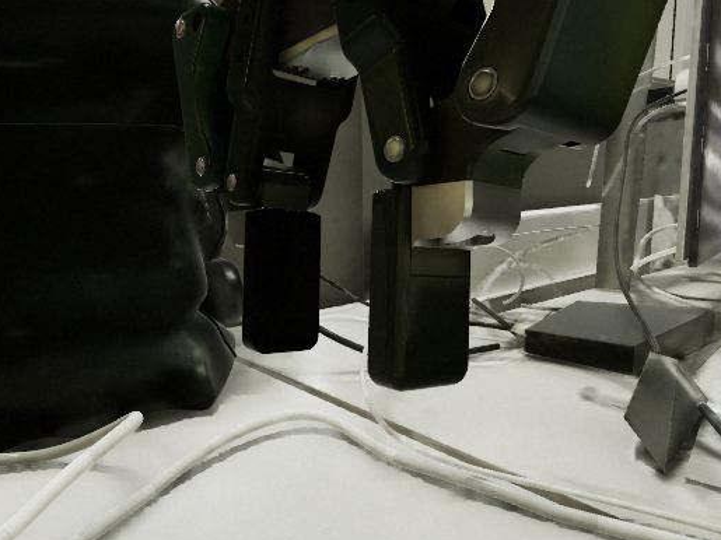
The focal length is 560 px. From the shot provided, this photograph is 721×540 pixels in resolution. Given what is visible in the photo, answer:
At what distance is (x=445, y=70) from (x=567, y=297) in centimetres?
86.8

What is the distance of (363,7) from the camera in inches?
4.10

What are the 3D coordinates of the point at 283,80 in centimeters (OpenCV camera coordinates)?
(-2.1, -4.7, 13.8)

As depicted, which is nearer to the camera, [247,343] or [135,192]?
[247,343]

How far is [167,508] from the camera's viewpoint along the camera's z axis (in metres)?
0.307

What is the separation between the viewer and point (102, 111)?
0.398 m

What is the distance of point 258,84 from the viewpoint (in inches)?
5.24

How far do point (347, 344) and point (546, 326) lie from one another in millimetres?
228

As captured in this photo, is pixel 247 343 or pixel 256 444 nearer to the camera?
pixel 247 343

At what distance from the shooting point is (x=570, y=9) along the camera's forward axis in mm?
85

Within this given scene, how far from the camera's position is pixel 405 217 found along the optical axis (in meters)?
0.107

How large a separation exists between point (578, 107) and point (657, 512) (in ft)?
0.988

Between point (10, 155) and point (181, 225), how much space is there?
14.7cm

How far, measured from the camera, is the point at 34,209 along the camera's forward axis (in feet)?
1.197

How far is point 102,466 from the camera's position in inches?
13.66

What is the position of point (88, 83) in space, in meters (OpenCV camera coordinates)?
(-0.210, -0.144, 0.391)
